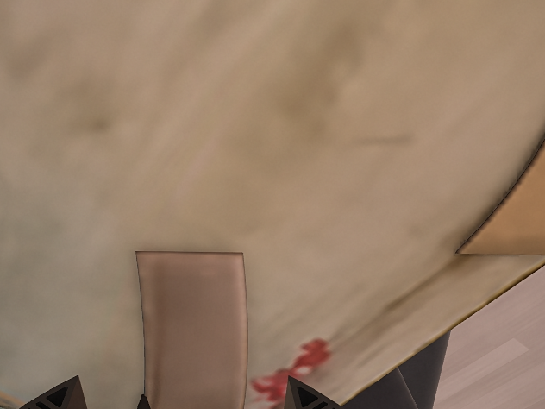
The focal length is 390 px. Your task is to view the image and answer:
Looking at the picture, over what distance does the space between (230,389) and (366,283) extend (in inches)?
2.84

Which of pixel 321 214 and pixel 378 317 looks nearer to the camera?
pixel 321 214

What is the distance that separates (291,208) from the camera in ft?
0.415

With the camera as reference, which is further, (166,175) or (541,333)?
(541,333)

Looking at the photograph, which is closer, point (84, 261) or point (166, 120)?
point (166, 120)

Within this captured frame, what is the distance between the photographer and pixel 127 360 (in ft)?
0.503

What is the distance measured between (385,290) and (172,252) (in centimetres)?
7.7

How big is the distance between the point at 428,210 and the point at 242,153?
0.205 feet

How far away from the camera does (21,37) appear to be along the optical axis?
8.9 cm

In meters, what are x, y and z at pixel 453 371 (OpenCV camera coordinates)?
(0.427, 0.404, 1.064)

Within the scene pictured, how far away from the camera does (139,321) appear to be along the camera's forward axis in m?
0.143

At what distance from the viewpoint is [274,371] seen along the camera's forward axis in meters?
0.167

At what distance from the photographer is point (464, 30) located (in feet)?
0.349

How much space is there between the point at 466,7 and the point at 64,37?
0.328ft

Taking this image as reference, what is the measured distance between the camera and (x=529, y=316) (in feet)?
3.240

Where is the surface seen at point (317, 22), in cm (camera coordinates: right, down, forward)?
(1.1, -4.5, 9.9)

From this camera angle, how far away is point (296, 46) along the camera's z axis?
3.99 inches
